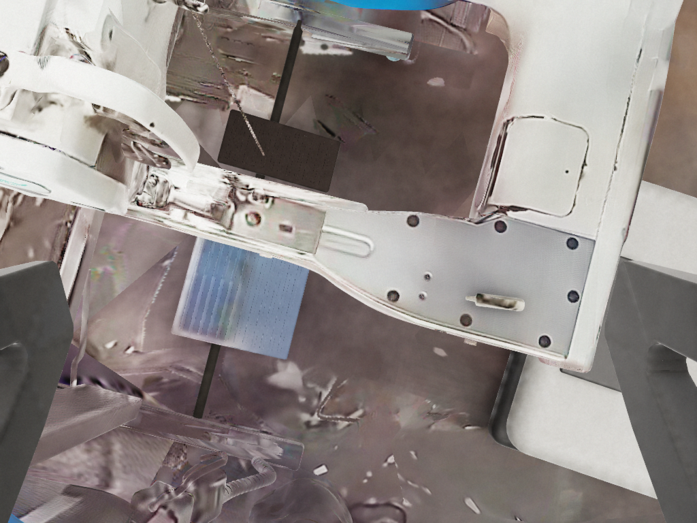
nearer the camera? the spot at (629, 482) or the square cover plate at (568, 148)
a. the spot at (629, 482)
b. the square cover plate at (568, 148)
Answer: b
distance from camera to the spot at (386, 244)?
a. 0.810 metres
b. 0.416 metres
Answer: b
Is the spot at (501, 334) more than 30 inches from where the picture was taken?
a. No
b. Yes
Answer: a
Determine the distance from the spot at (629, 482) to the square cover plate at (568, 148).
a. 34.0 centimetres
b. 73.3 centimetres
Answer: b
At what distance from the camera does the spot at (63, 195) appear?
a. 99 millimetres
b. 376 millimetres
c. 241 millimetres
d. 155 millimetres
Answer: c
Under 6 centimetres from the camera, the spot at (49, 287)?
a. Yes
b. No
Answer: b
